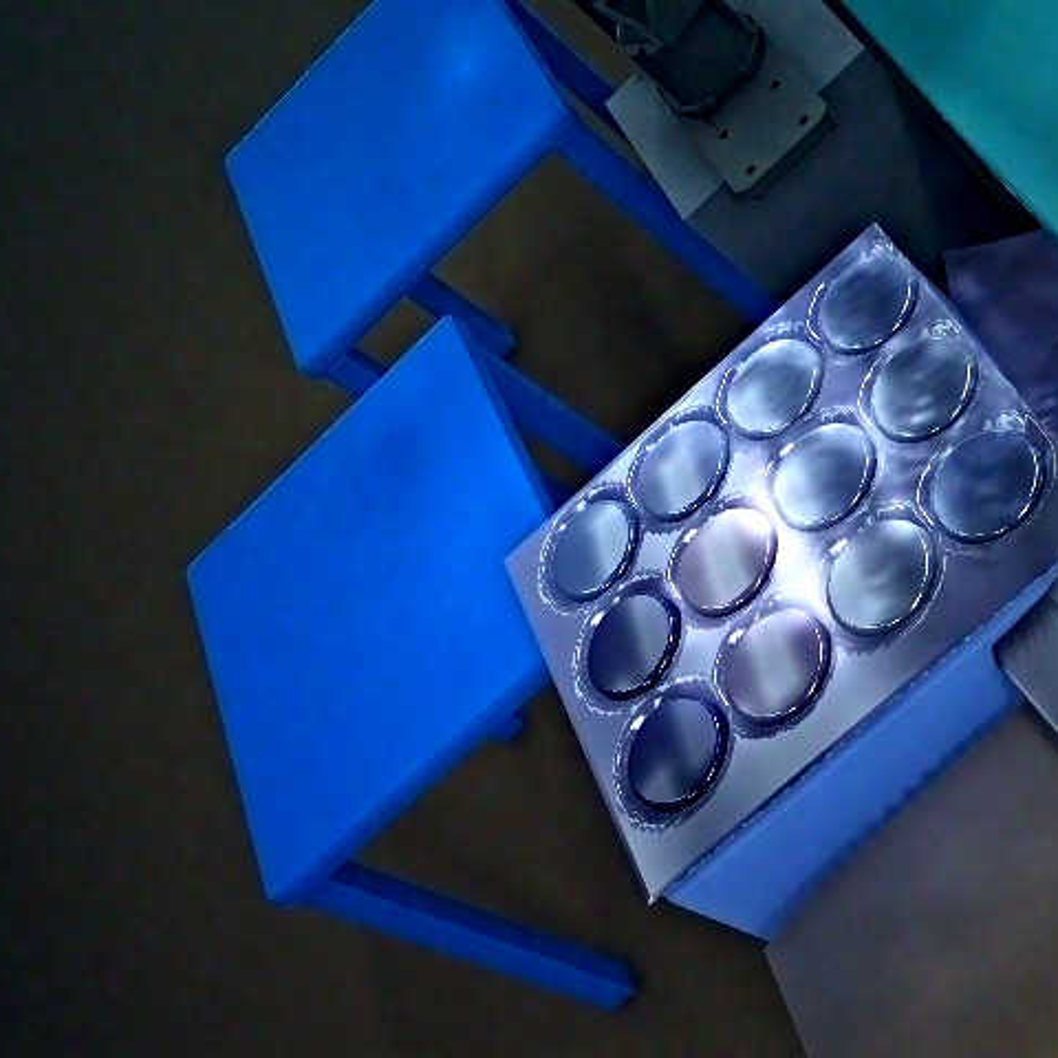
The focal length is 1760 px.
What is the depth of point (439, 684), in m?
1.431
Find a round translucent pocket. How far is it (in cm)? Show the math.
Position in the image: (900, 576)
Edges: (837, 622), (926, 533)
Size in the image = sqrt((926 - 837)**2 + (622 - 533)**2) = 126 px
Real size ~ 6.2 cm
Distance from the camera = focal length * real size / size in the image = 1760 * 6.2 / 126 = 86.6 cm
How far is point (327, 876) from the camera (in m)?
1.456
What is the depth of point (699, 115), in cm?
102.2
